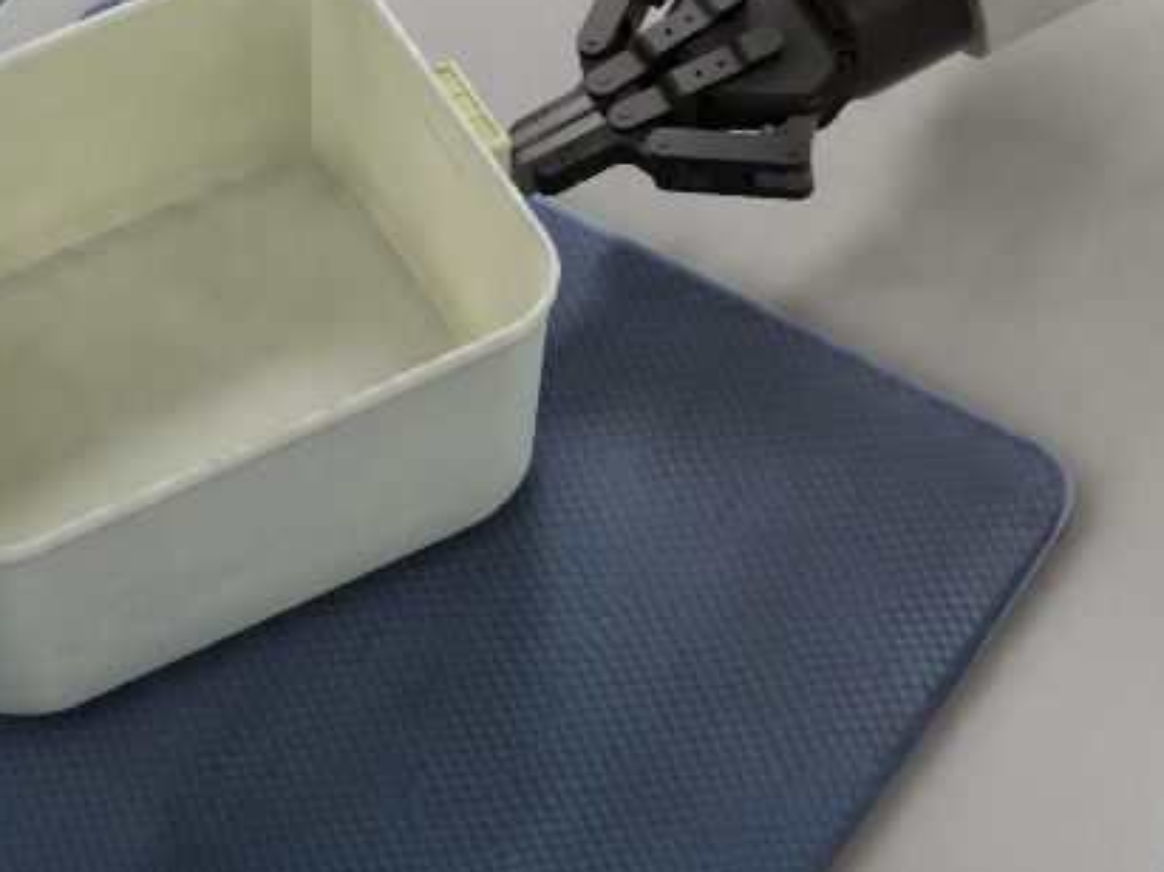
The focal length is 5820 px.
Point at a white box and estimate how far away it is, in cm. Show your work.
Position in the image: (66, 301)
Endpoints: (41, 37), (288, 608)
Span in the image = sqrt((288 - 41)**2 + (608 - 37)**2) = 622 px
True span ~ 22.3 cm
Distance = focal length * true span / span in the image = 5820 * 22.3 / 622 = 208.7 cm
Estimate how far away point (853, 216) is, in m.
2.203
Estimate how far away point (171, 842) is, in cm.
201.8
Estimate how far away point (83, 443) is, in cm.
211.5
